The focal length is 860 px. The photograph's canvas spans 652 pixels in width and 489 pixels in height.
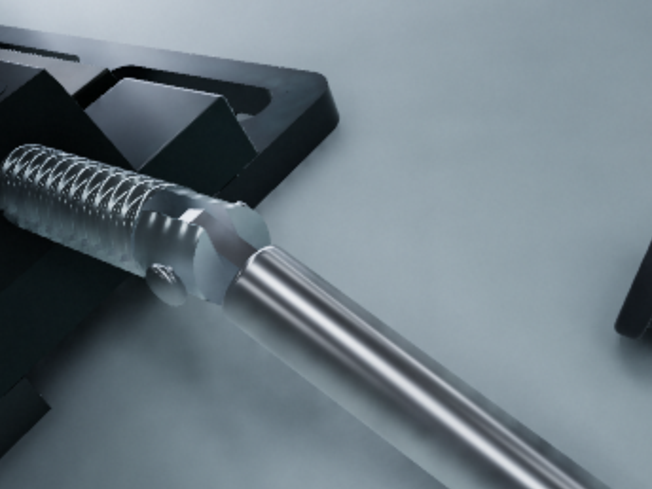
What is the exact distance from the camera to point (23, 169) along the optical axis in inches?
4.95

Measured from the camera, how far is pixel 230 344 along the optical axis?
0.14 m

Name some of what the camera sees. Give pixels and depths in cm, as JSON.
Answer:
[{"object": "black bench vise", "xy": [50, 213], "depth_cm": 12.0}]

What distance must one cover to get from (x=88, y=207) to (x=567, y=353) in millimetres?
69

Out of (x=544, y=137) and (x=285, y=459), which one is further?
(x=544, y=137)

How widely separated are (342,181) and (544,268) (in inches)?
1.95

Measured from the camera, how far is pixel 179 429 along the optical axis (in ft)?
0.44

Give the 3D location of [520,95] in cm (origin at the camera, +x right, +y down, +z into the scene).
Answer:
(3.9, -2.9, 17.1)

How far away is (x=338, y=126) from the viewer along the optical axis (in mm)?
184

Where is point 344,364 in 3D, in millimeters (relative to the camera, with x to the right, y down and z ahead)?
(2, 14, 96)

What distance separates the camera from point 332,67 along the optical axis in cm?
20.4

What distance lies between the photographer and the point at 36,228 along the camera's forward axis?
0.12 metres

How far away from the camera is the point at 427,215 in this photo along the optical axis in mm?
153

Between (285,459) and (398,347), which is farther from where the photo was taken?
(285,459)

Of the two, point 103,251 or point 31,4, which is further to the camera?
point 31,4

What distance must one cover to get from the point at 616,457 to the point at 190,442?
6.3 cm

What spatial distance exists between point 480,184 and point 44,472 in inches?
3.48

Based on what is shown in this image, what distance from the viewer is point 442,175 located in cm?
16.0
